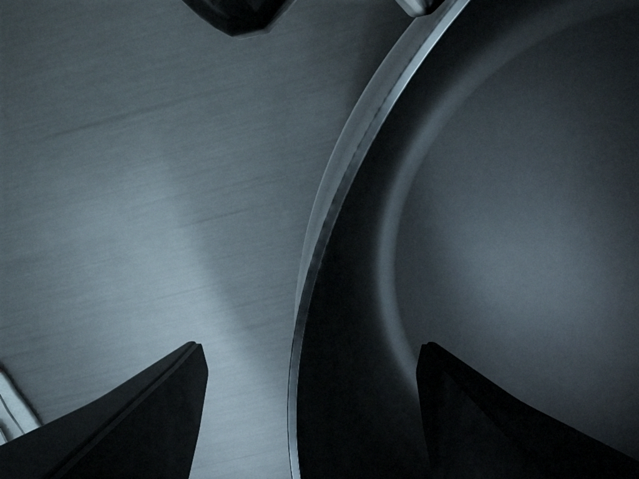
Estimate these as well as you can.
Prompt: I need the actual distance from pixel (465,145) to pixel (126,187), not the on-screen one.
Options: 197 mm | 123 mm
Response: 123 mm

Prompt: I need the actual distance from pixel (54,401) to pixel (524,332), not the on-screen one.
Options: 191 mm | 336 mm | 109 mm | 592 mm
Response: 191 mm

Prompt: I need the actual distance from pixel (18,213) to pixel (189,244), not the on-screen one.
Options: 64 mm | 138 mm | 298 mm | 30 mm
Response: 64 mm

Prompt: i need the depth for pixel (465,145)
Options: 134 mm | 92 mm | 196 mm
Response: 196 mm

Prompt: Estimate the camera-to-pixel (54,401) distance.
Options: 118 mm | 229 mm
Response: 229 mm

